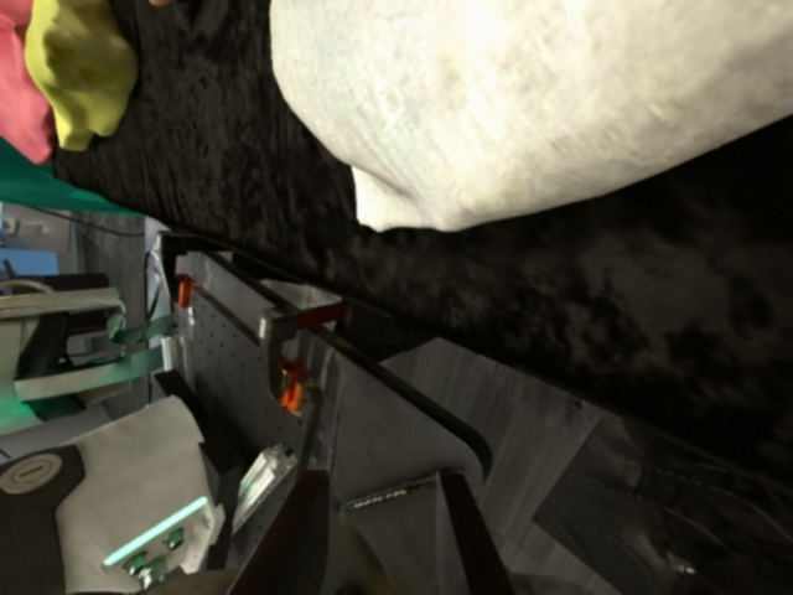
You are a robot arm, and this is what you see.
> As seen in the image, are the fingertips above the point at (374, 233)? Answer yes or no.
No.
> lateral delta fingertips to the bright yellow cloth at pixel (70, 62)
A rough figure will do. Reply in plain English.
Roughly 23cm left for the bright yellow cloth at pixel (70, 62).
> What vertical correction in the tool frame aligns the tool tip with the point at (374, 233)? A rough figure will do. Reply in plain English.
The TCP, moving up or down in gripper coordinates to center on the point at (374, 233), needs to go 8cm up.
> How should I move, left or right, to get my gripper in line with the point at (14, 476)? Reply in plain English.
From what I can see, left.
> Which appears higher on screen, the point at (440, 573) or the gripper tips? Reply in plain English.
The gripper tips are higher in the photo.
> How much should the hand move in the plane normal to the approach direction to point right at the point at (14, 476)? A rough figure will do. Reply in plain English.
The sideways and vertical offset from the gripper's axis to the point at (14, 476) is 30cm left and 7cm down.
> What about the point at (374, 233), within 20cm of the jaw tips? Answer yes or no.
yes
